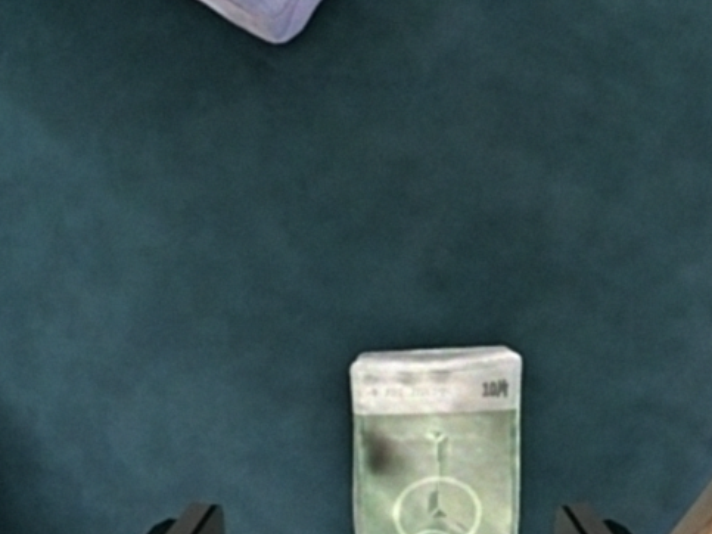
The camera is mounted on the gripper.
Q: How far off is the surface at (x=559, y=196) from whoever took this picture?
1) 20 centimetres
2) 13 centimetres
A: 1)
Q: Camera distance of the surface at (x=358, y=185)?
1) 14 centimetres
2) 21 centimetres
A: 2)
Q: Range to the surface at (x=2, y=353)?
1) 181 centimetres
2) 91 centimetres
3) 46 centimetres
4) 23 centimetres
A: 4)
Q: Find the depth of the surface at (x=391, y=158).
1) 21 centimetres
2) 41 centimetres
A: 1)
Q: Give me the range from the camera to the surface at (x=669, y=363).
1) 37 centimetres
2) 65 centimetres
3) 20 centimetres
A: 3)
Q: Give the 3D distance separating the surface at (x=367, y=351) and the surface at (x=358, y=185).
1) 6 centimetres
2) 3 centimetres
3) 27 centimetres
4) 13 centimetres
A: 1)
Q: Let me check the distance from the surface at (x=391, y=158) to the surface at (x=254, y=170).
1) 3 centimetres
2) 7 centimetres
3) 10 centimetres
4) 5 centimetres
A: 4)
